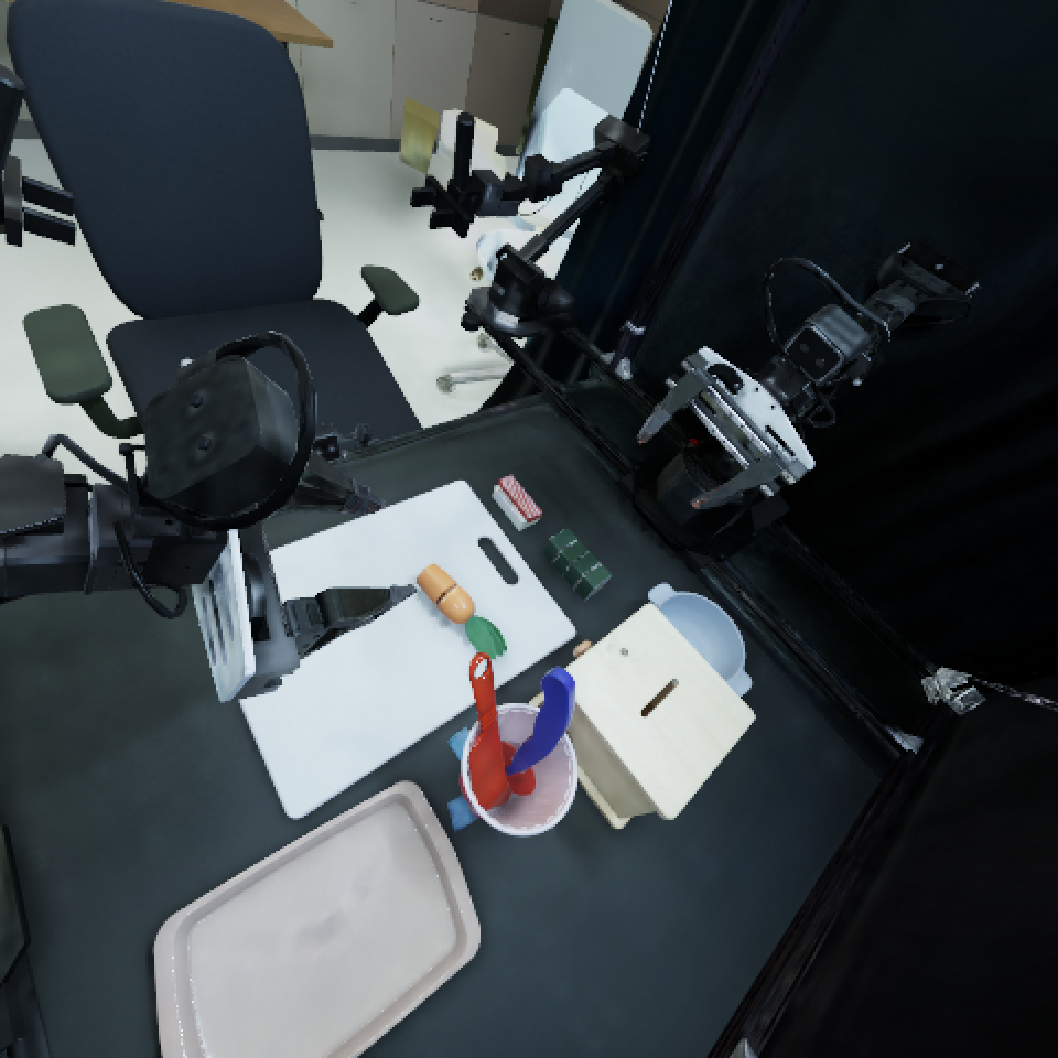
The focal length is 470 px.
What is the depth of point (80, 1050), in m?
0.326
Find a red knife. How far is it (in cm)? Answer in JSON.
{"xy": [486, 794], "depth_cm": 43.3}
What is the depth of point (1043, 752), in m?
0.483
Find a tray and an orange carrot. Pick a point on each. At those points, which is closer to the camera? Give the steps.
Tray: at (355, 907), depth ≈ 40.0 cm
Orange carrot: at (477, 624), depth ≈ 54.1 cm
Compare the depths: 40.0 < 54.1
Answer: tray
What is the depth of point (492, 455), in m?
0.753
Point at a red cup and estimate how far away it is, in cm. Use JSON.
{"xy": [556, 794], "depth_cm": 41.0}
